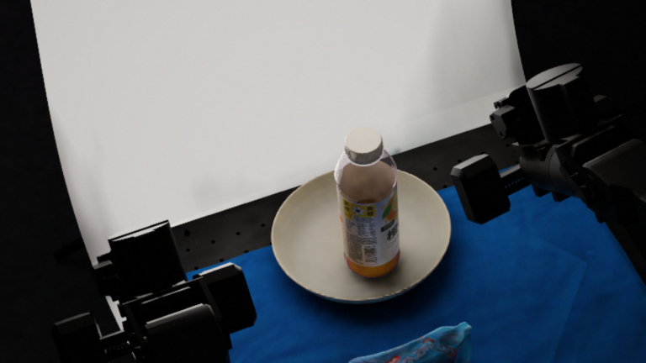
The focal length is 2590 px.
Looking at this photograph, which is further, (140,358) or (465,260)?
(465,260)

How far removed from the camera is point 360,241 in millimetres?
2813

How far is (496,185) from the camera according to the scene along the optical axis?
8.448 feet

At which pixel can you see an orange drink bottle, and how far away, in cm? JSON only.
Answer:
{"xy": [361, 213], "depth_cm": 277.6}

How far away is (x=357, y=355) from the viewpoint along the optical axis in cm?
279.7

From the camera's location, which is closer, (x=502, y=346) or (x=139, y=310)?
(x=139, y=310)

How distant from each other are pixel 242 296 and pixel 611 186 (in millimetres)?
359

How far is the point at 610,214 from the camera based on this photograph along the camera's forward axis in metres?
2.435

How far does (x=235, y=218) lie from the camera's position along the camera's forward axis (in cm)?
294.8

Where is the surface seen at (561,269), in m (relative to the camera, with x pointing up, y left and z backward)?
(-0.097, -0.263, -2.855)

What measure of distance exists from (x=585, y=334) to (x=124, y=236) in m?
0.678

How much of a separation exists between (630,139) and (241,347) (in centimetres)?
55.6

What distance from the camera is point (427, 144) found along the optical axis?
3.000m

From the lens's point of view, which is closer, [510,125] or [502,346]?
[510,125]

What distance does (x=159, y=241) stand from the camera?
2293mm

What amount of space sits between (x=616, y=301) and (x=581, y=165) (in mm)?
368

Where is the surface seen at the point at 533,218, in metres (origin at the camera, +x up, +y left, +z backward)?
(-0.042, -0.236, -2.908)

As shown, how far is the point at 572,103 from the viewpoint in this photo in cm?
245.9
